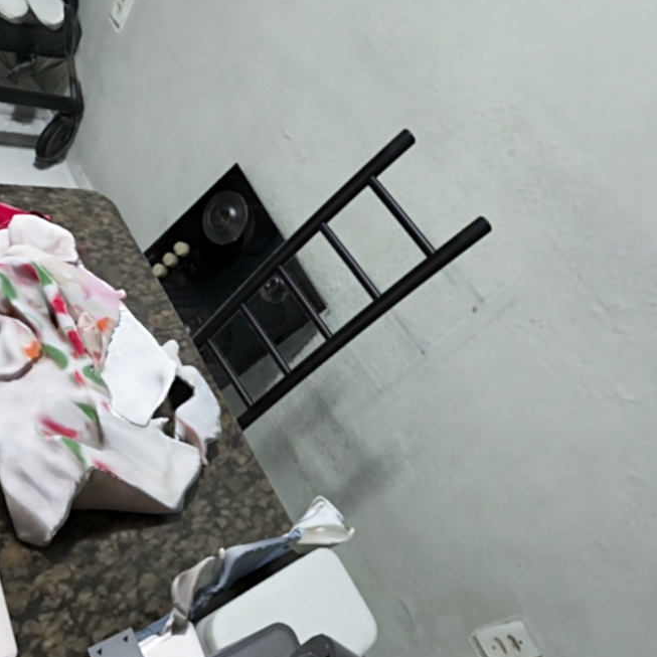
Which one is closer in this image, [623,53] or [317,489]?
[623,53]

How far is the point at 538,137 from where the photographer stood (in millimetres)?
1024

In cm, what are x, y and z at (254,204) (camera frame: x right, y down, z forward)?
(-18.7, -29.6, 137.9)

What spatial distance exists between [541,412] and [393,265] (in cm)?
40.8

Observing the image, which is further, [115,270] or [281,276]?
[281,276]

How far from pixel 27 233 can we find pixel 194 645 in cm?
42.9

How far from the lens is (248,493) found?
0.681 meters

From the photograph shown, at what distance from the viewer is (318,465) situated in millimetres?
1401

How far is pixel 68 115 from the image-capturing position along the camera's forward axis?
186.1 cm

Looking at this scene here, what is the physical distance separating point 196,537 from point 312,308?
1.279 ft

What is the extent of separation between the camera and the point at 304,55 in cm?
130.8

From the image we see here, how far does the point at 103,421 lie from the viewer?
19.52 inches

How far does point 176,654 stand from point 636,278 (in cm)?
86.5

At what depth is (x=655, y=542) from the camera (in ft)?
3.174

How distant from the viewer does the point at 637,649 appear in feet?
3.271

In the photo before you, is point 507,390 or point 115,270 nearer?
point 115,270

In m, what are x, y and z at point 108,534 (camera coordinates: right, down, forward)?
(-0.223, 0.209, 0.541)

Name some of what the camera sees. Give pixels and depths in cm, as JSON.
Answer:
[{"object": "white printed garment", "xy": [42, 475], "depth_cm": 45.0}, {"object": "chair", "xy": [473, 236], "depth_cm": 76.3}, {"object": "crumpled white garment", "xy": [144, 372], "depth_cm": 58.1}]
